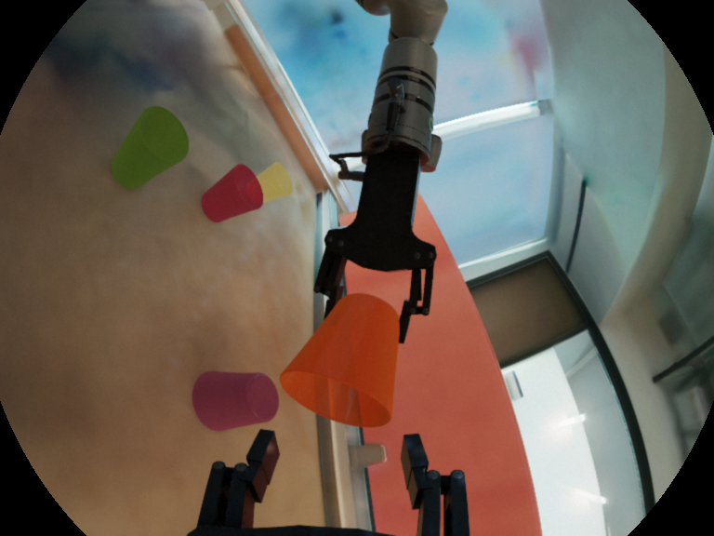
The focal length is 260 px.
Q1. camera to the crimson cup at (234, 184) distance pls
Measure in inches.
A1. Maybe 12.6in.

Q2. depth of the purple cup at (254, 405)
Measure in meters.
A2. 0.221m, roughly.

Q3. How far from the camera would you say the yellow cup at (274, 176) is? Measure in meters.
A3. About 0.466m from the camera.

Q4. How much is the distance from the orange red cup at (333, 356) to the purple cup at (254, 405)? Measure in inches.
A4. It's about 5.8in.

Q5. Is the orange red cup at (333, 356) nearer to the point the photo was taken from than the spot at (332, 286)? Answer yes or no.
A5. Yes

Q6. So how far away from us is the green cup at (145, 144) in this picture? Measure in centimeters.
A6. I'd say 17.1cm.

